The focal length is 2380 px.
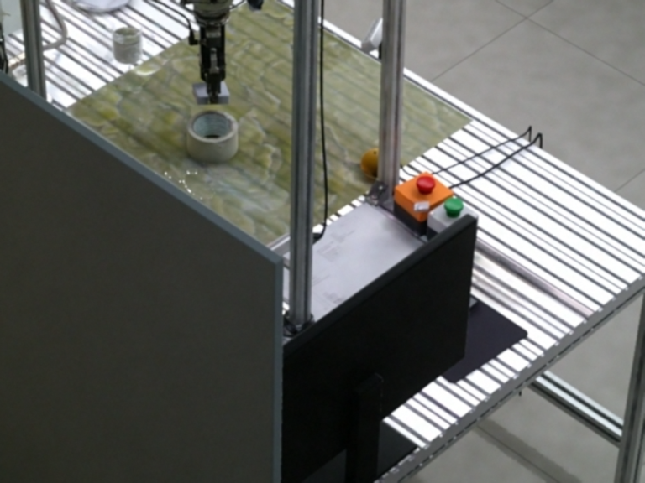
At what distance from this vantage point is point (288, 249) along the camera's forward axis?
425.0cm

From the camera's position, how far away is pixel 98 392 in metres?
3.833

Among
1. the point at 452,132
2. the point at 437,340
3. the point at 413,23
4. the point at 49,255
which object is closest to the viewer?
the point at 49,255

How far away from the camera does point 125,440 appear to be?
385.2 centimetres

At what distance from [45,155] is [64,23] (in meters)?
1.448

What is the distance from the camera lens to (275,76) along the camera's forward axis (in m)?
4.883

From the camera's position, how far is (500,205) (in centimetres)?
462.3

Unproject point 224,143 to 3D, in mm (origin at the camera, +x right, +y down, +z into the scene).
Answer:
(-191, -191, 4651)

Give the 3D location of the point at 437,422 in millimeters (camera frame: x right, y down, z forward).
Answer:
(202, 318, 4184)

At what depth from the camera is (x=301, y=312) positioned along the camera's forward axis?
4.284 m

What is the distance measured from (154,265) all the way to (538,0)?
3.025 meters

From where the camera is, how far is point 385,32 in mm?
4365

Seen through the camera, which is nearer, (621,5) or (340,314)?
(340,314)

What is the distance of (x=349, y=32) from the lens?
6.218 m

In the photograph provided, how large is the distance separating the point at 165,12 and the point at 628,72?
1557mm

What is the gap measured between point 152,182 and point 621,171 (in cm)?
262.6

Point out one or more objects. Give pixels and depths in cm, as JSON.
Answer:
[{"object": "clear cup", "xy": [126, 52], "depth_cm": 487.0}]

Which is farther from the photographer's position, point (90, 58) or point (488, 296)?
point (90, 58)
